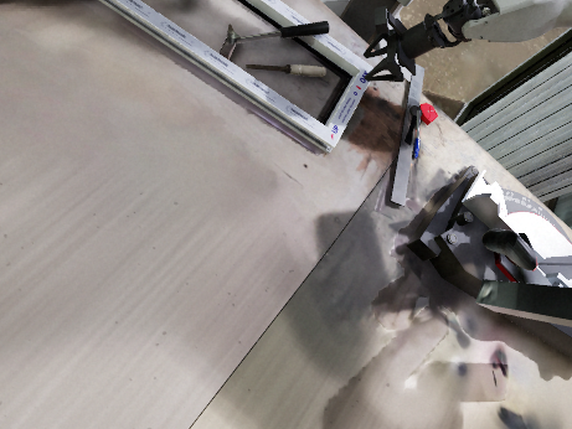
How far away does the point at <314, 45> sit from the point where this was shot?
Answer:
99.9 centimeters.
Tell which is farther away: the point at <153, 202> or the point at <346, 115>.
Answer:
The point at <346, 115>.
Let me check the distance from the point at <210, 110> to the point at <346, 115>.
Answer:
29.0 centimeters.
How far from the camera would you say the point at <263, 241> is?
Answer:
81.5 centimeters.
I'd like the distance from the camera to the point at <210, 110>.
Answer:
86.9 centimeters.
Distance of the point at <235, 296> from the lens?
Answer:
76.4 centimeters.
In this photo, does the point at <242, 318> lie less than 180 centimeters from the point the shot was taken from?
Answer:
Yep.
